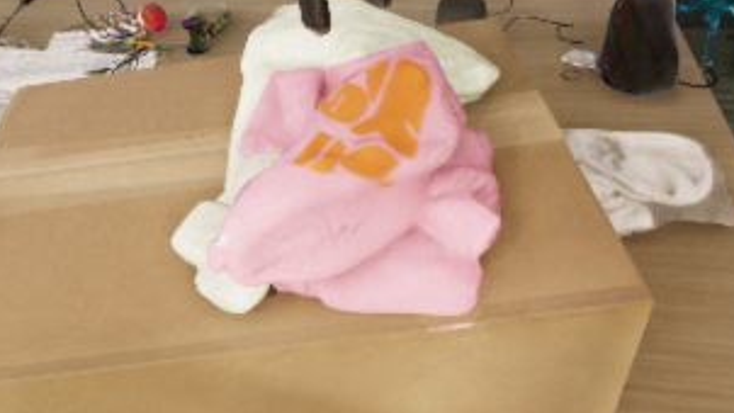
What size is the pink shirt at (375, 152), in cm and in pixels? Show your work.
True size ≈ 17.9 cm
Endpoints: (336, 308), (402, 46)
Size in pixels = sqrt((402 - 336)^2 + (308 - 46)^2) = 270 px
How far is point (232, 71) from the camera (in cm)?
57.2
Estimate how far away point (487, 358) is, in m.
0.355
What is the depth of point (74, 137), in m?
0.513
